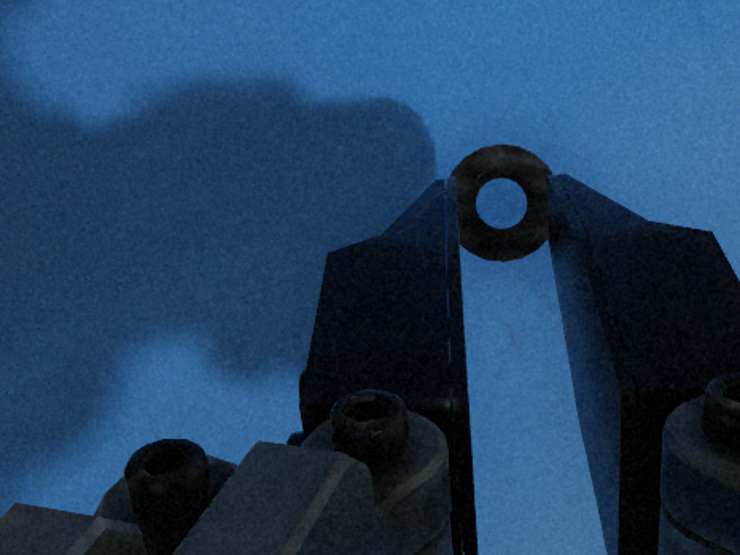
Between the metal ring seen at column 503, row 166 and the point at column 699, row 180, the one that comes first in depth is the metal ring seen at column 503, row 166.
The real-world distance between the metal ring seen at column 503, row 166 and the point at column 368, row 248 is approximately 4 cm.
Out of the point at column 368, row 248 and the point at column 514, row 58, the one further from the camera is the point at column 514, row 58.
